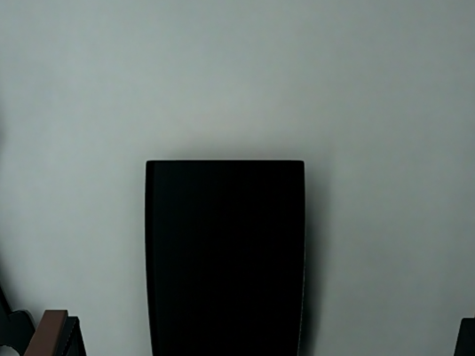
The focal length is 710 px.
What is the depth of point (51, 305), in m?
0.245
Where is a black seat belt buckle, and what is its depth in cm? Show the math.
Location: (217, 265)
Endpoints: (148, 309), (301, 309)
Apparent span = 301 - 148 = 153 px
Physical span ≈ 4.7 cm
Depth = focal length × physical span / apparent span = 710 × 4.7 / 153 = 21.8 cm
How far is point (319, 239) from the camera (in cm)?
24.6
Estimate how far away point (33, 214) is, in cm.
24.6
